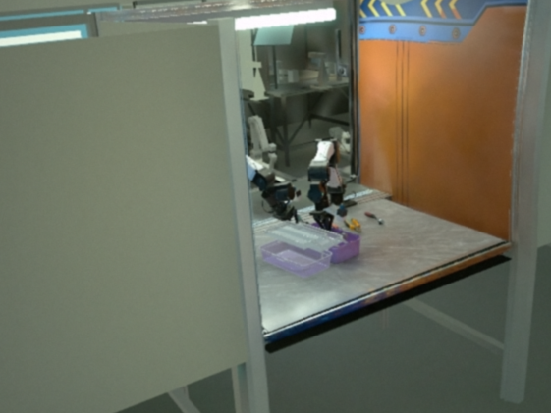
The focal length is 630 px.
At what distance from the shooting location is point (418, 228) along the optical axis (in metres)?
2.73

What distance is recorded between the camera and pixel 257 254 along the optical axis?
2571 mm

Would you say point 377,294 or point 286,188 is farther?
point 286,188

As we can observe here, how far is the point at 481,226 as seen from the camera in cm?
272.4

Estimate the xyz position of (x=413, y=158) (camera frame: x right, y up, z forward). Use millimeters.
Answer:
(644, 225, 2989)

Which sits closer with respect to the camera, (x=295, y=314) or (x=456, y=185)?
(x=295, y=314)

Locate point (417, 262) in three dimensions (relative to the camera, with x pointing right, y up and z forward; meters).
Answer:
(0.540, -0.212, 2.411)

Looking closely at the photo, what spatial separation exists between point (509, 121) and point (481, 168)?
0.24m

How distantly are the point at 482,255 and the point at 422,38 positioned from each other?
0.98 m

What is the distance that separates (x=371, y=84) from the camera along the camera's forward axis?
3125 mm

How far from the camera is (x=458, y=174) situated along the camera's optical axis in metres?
2.76

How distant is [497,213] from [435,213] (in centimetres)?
35.4

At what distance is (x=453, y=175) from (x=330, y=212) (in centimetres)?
63.9

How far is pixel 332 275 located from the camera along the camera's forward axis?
2.35 metres

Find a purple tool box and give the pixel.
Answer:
(294, 255)

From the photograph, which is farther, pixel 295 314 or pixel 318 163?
pixel 318 163

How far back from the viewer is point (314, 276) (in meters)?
2.35

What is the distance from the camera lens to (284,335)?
6.679ft
